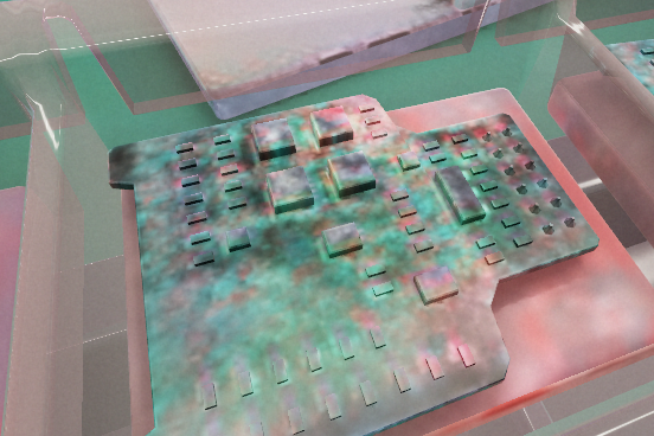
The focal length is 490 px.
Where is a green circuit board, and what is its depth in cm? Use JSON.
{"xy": [265, 364], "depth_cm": 6.0}
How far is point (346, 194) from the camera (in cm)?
7.7
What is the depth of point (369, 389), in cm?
5.9
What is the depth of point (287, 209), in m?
0.074
